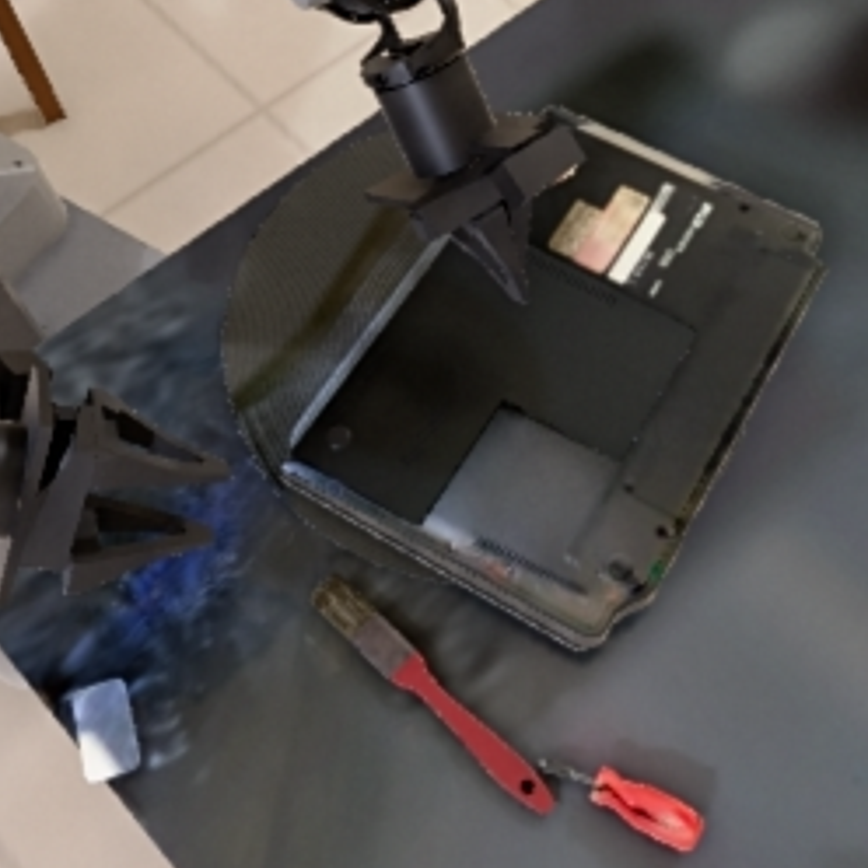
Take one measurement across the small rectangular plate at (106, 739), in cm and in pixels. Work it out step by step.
True span ≈ 5.3 cm
Edge pixels: (96, 686), (114, 776)
Apparent span = √((114 − 96)² + (776 − 686)²) = 92 px
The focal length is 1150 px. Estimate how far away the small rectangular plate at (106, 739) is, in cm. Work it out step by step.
Distance = focal length × true span / apparent span = 1150 × 5.3 / 92 = 66.2 cm
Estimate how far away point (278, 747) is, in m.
0.68
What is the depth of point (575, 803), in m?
0.67
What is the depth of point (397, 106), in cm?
64.1
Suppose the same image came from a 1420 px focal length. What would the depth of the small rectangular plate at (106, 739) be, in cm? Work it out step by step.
Distance = focal length × true span / apparent span = 1420 × 5.3 / 92 = 81.8 cm
